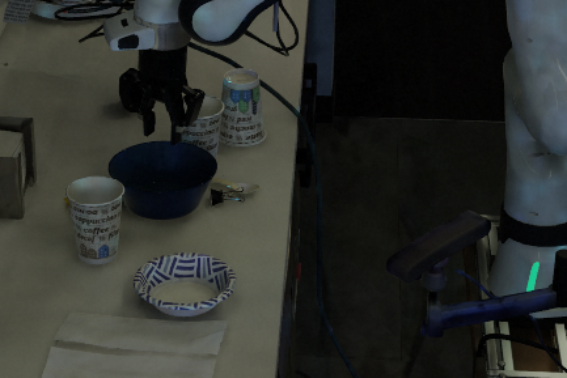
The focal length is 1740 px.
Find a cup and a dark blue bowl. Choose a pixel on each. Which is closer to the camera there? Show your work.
Cup: at (102, 209), depth ≈ 260.1 cm
Dark blue bowl: at (165, 166), depth ≈ 287.2 cm
Comparison: 260.1 < 287.2
Closer: cup
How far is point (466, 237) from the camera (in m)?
2.163
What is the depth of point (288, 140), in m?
3.020
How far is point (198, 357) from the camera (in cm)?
244.2
